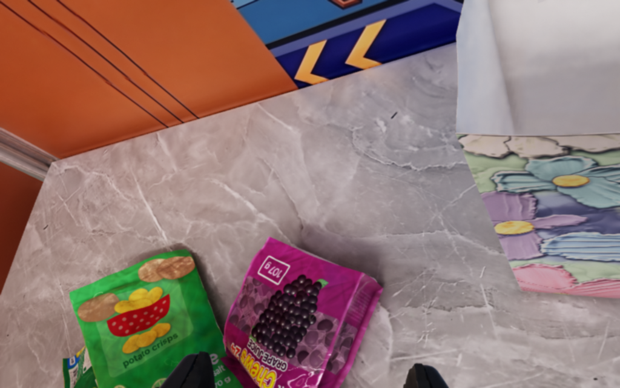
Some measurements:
fingers to the purple snack bag located at [302, 293] forward along the gripper's pointing direction (inches): 10.1
left/right shift for the purple snack bag located at [302, 293] (inches): 0.8 to the left
alignment offset from the tool axis to the surface at [496, 26] (inches): 4.1 to the right / 1.4 up
distance from fingertips to the surface at [511, 313] (inches): 13.9
gripper lateral delta to the surface at [404, 378] (inches): 3.1 to the right
gripper approach offset of the surface at [496, 26] (inches): 9.2
TCP approach distance the surface at [404, 378] (inches): 8.2
